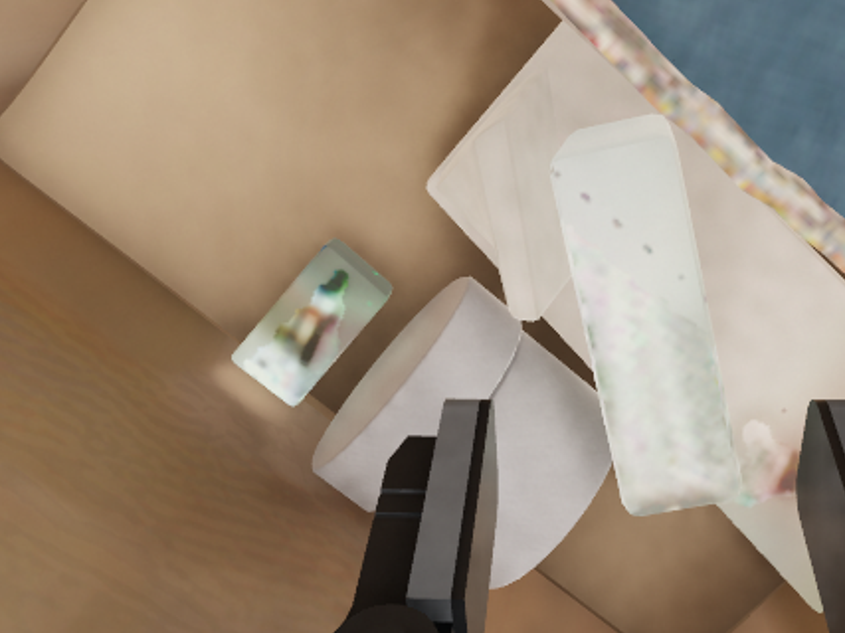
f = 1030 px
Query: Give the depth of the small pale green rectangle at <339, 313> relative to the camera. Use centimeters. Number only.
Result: 24.1
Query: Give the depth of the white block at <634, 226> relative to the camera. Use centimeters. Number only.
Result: 17.4
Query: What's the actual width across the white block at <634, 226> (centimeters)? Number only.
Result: 2.2
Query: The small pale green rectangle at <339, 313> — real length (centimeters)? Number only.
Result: 3.9
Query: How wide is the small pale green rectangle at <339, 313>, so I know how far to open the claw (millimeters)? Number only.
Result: 19
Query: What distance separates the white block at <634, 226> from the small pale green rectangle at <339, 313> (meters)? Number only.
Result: 0.096
